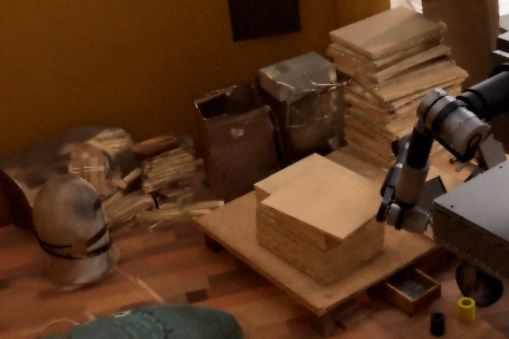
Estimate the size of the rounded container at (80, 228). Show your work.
Physical span ≈ 36.6 cm
Edges: (55, 176), (89, 281)
Apparent span = √((89 - 55)² + (281 - 176)²) = 110 px
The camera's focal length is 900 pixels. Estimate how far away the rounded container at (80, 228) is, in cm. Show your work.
Depth = focal length · physical span / apparent span = 900 · 36.6 / 110 = 299.5 cm
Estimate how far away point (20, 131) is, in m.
3.23
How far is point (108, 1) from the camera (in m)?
3.12
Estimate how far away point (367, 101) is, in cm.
306.6
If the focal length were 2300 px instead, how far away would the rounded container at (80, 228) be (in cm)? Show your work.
Depth = focal length · physical span / apparent span = 2300 · 36.6 / 110 = 765.3 cm
